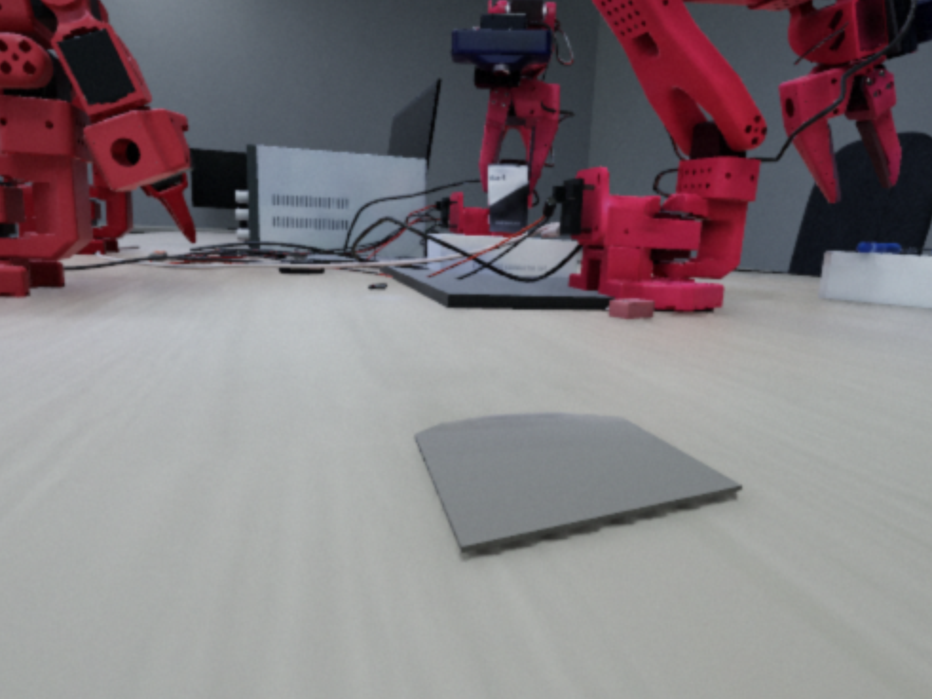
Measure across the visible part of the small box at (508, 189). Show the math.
Physical span: about 6.3 cm
Endpoints: (508, 163), (508, 233)
Span in pixels = 233 - 163 = 70 px
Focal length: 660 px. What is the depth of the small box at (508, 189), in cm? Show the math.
Depth = focal length * physical span / span in pixels = 660 * 6.3 / 70 = 59.4 cm
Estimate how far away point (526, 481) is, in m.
0.120
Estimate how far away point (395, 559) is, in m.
0.094
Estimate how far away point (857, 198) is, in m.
1.920
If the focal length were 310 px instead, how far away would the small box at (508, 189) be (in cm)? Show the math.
Depth = focal length * physical span / span in pixels = 310 * 6.3 / 70 = 27.9 cm
